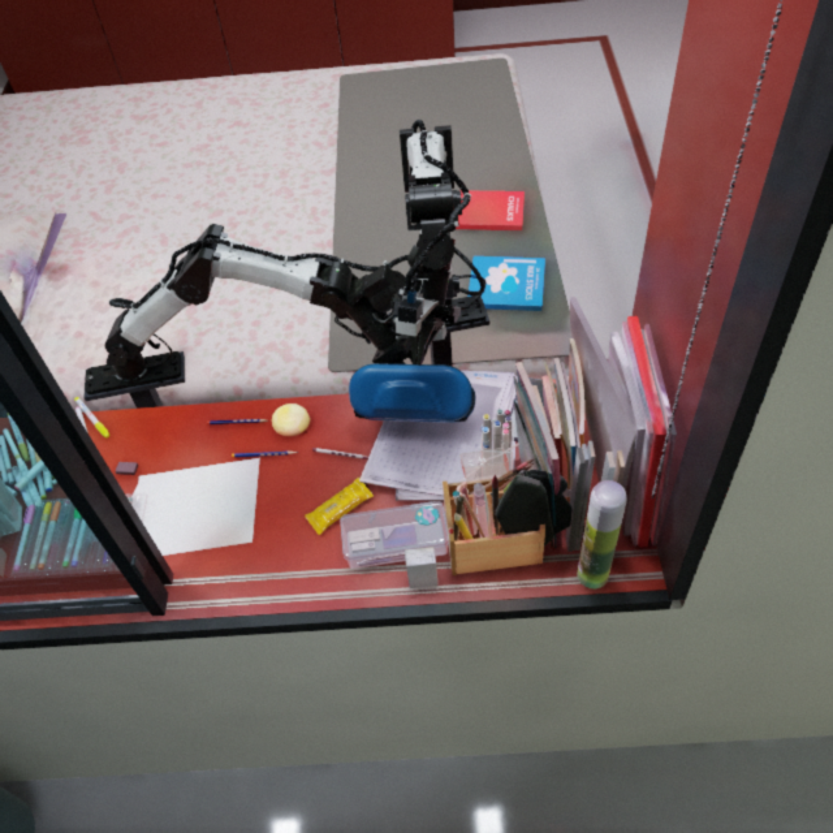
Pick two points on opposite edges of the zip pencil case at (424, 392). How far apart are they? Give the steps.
Physical size: about 23.3 cm
Edge pixels: (348, 391), (474, 394)
Size in the image = sqrt((474 - 348)^2 + (394 - 391)^2) = 126 px
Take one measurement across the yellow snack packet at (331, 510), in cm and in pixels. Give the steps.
Physical size: about 12.4 cm
Edge pixels: (311, 525), (365, 486)
Size in the image = sqrt((365 - 311)^2 + (525 - 486)^2) = 67 px
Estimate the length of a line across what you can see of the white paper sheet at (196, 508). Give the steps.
Physical size: about 21.1 cm
Edge pixels: (143, 516), (256, 499)
Size in the image = sqrt((256 - 143)^2 + (516 - 499)^2) = 114 px
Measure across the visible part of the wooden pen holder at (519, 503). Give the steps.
Physical size: about 20.3 cm
Edge pixels: (446, 523), (571, 507)
Size in the image = sqrt((571 - 446)^2 + (523 - 507)^2) = 126 px
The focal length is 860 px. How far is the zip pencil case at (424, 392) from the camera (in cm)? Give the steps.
Distance = focal length * physical size / size in the image = 860 * 23.3 / 126 = 159.0 cm
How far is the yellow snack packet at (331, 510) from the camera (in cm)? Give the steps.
Distance = focal length * physical size / size in the image = 860 * 12.4 / 67 = 159.2 cm
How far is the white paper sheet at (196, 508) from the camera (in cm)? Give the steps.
Distance = focal length * physical size / size in the image = 860 * 21.1 / 114 = 159.2 cm
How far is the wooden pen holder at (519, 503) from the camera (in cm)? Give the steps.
Distance = focal length * physical size / size in the image = 860 * 20.3 / 126 = 138.6 cm
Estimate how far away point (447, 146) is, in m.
1.503
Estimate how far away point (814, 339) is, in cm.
93.3
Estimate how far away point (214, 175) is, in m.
2.787
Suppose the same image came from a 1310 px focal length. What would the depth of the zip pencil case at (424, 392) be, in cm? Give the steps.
Distance = focal length * physical size / size in the image = 1310 * 23.3 / 126 = 242.2 cm
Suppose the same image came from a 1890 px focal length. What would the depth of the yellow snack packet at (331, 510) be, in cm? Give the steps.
Distance = focal length * physical size / size in the image = 1890 * 12.4 / 67 = 349.8 cm
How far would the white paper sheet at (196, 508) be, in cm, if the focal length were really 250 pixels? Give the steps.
Distance = focal length * physical size / size in the image = 250 * 21.1 / 114 = 46.3 cm
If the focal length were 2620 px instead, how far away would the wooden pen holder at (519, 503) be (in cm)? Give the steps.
Distance = focal length * physical size / size in the image = 2620 * 20.3 / 126 = 422.1 cm
